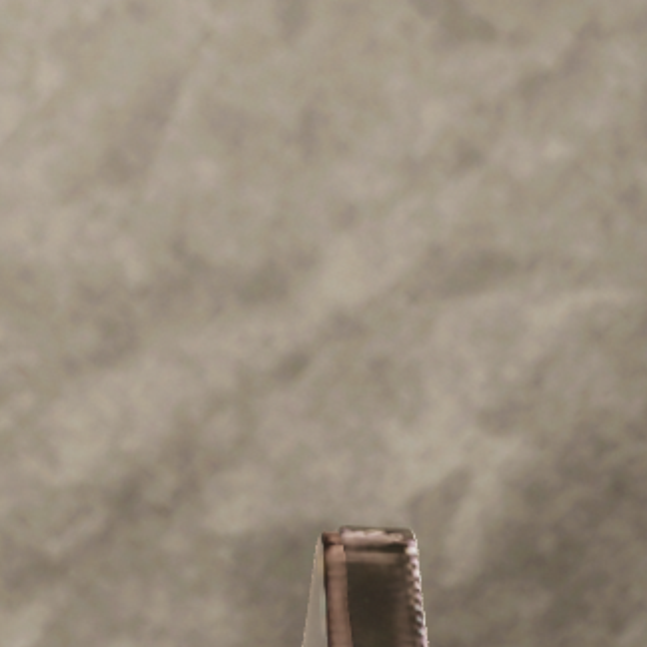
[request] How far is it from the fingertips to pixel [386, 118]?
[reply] approximately 10.5 cm
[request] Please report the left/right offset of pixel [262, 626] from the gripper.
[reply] 2.0 cm right
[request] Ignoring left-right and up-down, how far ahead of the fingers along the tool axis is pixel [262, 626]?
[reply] approximately 6.1 cm
